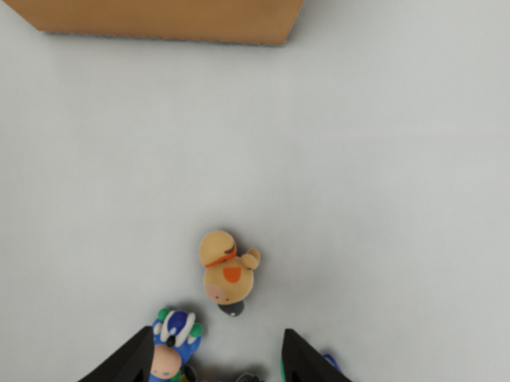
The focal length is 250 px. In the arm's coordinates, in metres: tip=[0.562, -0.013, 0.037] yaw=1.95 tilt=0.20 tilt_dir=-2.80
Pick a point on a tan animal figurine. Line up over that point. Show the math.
Tan animal figurine: at (228, 286)
Going straight down, the gripper lands at: (219, 287)
Error right in the image ≈ 0.005 m
Error up in the image ≈ 0.001 m
Image right, in the arm's axes = (cos(yaw), sin(yaw)) = (cos(1.95), sin(1.95)) = (-0.370, 0.929)
Image up, in the arm's axes = (-sin(yaw), cos(yaw)) = (-0.929, -0.370)
Move = error right × image right + error up × image up = 0.005 × (-0.370, 0.929) + 0.001 × (-0.929, -0.370) = (-0.003, 0.004) m
Target = tip + move = (0.562, -0.013) + (-0.003, 0.004) = (0.559, -0.009) m
Distance to move = √((-0.003)² + 0.004²) = 0.005 m
Lined up already (within 0.02 m)? 0.005 < 0.02, so yes
